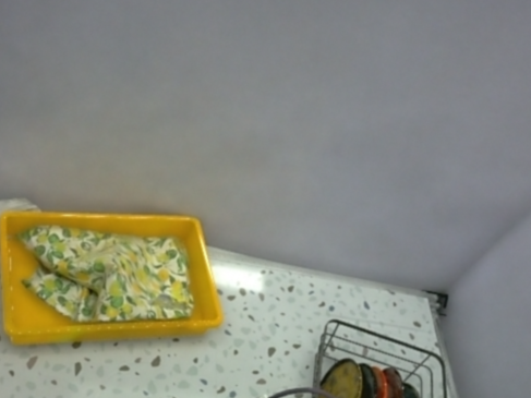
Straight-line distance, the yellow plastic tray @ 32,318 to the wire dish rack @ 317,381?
50.1 cm
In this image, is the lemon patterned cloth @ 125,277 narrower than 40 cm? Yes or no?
Yes
